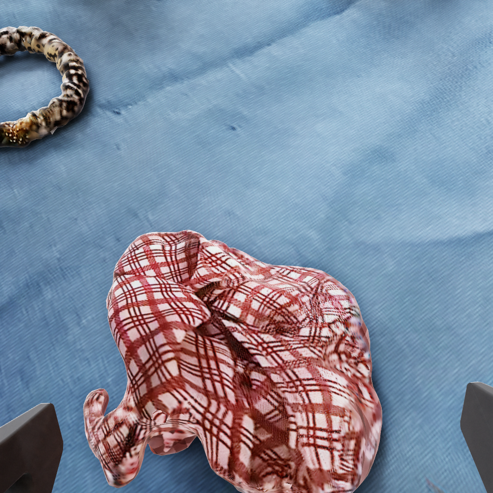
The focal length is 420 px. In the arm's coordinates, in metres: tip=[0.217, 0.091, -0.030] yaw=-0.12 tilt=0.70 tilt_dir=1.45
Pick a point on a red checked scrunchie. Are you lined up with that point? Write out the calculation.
Red checked scrunchie: pixel (236, 349)
Going straight down, the gripper lands at: (260, 410)
Gap right in the picture ≈ -0.006 m
Gap up in the picture ≈ 0.017 m
Picture right, in the arm's axes = (cos(yaw), sin(yaw)) = (cos(-0.12), sin(-0.12)) = (0.993, -0.120)
Picture up, in the arm's axes = (-sin(yaw), cos(yaw)) = (0.120, 0.993)
Move = gap right × picture right + gap up × picture up = -0.006 × (0.993, -0.120) + 0.017 × (0.120, 0.993) = (-0.004, 0.018) m
Goal = tip + move = (0.217, 0.091) + (-0.004, 0.018) = (0.213, 0.109) m
Length of the move = √((-0.004)² + 0.018²) = 0.018 m
Lined up (within 0.02 m)? 0.018 < 0.02, so yes
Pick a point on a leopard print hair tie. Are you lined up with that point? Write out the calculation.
Leopard print hair tie: pixel (69, 110)
Going straight down, the gripper lands at: (260, 410)
Gap right in the picture ≈ -0.076 m
Gap up in the picture ≈ 0.126 m
Picture right, in the arm's axes = (cos(yaw), sin(yaw)) = (cos(-0.12), sin(-0.12)) = (0.993, -0.120)
Picture up, in the arm's axes = (-sin(yaw), cos(yaw)) = (0.120, 0.993)
Move = gap right × picture right + gap up × picture up = -0.076 × (0.993, -0.120) + 0.126 × (0.120, 0.993) = (-0.060, 0.134) m
Goal = tip + move = (0.217, 0.091) + (-0.060, 0.134) = (0.157, 0.225) m
Length of the move = √((-0.060)² + 0.134²) = 0.147 m
Lined up (within 0.02 m)? 0.147 ≥ 0.02, so no
